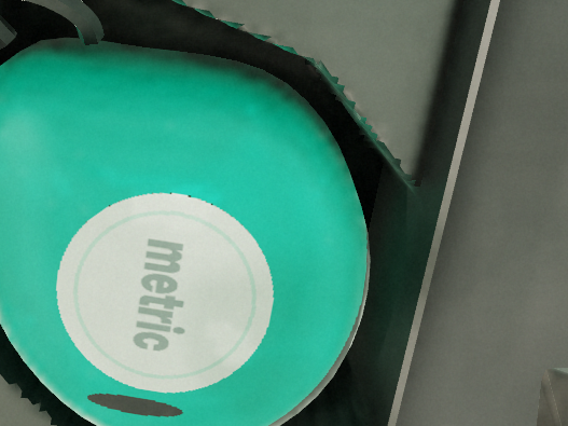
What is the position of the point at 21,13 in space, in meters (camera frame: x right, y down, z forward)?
(-0.042, -0.032, 0.158)

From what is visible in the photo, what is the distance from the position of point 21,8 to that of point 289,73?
4.4 cm

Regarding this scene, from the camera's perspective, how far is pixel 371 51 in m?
0.14

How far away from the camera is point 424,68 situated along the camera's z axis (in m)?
0.14

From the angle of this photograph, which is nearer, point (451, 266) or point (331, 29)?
point (331, 29)

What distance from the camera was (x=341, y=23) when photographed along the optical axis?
0.14m

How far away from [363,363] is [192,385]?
35 millimetres

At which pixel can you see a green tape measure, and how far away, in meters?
(230, 288), 0.136 meters

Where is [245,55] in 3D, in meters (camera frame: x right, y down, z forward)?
(-0.006, -0.025, 0.161)

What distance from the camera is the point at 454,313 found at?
183mm

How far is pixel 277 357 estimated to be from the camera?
0.14m

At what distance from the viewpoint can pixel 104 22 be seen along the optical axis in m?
0.16

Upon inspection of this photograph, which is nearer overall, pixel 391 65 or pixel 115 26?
pixel 391 65

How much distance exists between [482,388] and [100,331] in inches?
3.27

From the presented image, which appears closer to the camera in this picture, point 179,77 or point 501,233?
point 179,77

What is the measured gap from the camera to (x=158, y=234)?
0.435 feet

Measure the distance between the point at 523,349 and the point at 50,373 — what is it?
9.0 cm

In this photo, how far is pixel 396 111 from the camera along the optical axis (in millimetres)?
139
